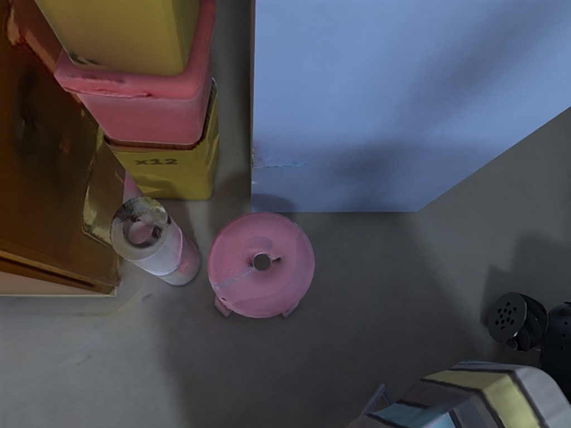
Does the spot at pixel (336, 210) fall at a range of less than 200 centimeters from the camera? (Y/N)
Y
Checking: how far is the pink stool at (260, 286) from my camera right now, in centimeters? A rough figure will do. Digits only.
74
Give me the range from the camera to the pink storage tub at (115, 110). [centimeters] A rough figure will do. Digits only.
57
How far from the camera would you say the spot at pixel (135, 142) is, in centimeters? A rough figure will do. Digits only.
69
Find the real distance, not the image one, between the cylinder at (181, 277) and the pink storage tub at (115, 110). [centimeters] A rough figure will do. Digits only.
46
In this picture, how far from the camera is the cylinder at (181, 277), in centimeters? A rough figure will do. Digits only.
89
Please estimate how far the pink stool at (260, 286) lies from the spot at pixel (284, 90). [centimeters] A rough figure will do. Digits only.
40
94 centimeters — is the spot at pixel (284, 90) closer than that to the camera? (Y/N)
Y
